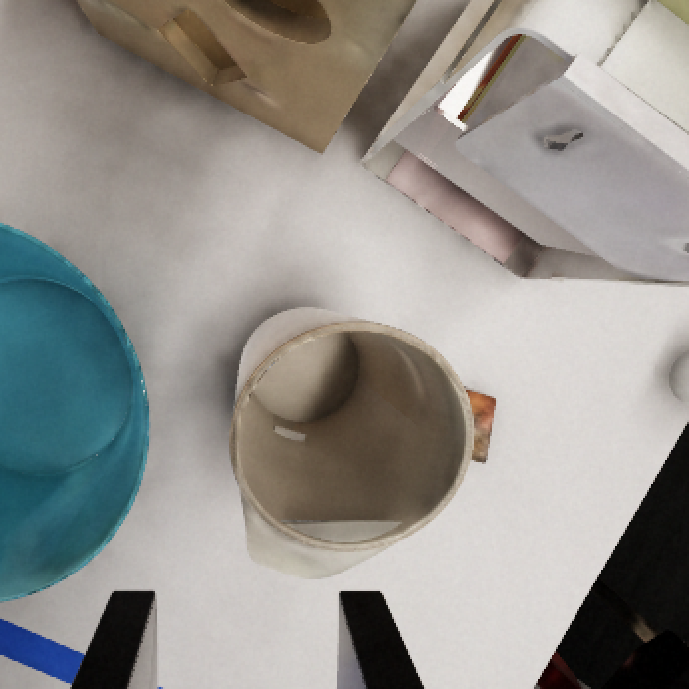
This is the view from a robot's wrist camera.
[request] From this vantage point, how far off is the mug at (377, 451)?
[reply] 0.199 metres
[request] At what distance from the camera does pixel (194, 299) appear?
[reply] 0.217 metres
[request] What's the distance from my viewpoint to the blue bowl at (14, 443)?
[reply] 0.205 metres
[request] Please compute the straight-line distance between the mug at (377, 451) and the blue bowl at (14, 443).
[reply] 0.210 metres
[request] Tell me the depth offset from pixel (307, 166) to pixel (301, 632).
[reply] 0.058 metres
[request] Depth-wise, which is further back, pixel (144, 327) or pixel (492, 329)?
[reply] Pixel (492, 329)
[request] Give me the depth of pixel (46, 686).
[reply] 0.243 metres
[request] Between pixel (144, 327) and pixel (46, 686), how far is it?
[reply] 0.246 metres
